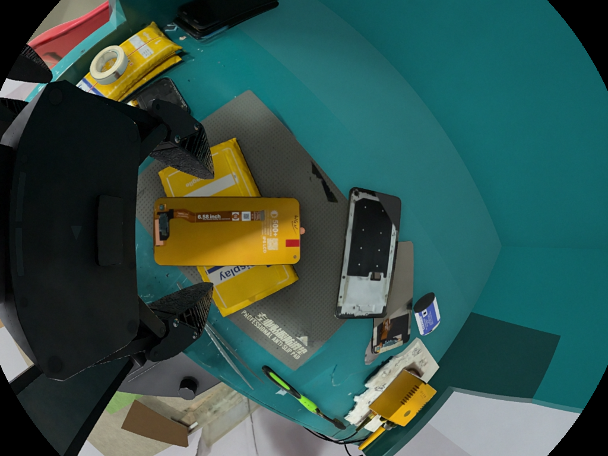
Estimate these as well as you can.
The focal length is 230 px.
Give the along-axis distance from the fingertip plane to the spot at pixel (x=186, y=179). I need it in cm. Approximately 1.8 cm.
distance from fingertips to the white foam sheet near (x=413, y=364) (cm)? The fingertips are 35.3 cm from the white foam sheet near (x=413, y=364).
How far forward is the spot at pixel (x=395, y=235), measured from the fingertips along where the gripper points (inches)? That'd be 3.9 in.
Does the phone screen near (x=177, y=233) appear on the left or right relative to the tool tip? Pretty sure it's left.
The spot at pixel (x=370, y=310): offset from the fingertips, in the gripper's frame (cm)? Measured from the fingertips in the gripper's own frame, the spot at pixel (x=370, y=310) lies 15.8 cm to the right, 10.1 cm down and 8.9 cm forward.
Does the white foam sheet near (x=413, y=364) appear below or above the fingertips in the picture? The white foam sheet near (x=413, y=364) appears below the fingertips in the picture.
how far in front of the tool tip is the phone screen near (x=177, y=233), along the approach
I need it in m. 0.013 m in the pointing direction.
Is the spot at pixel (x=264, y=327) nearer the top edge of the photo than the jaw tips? No.
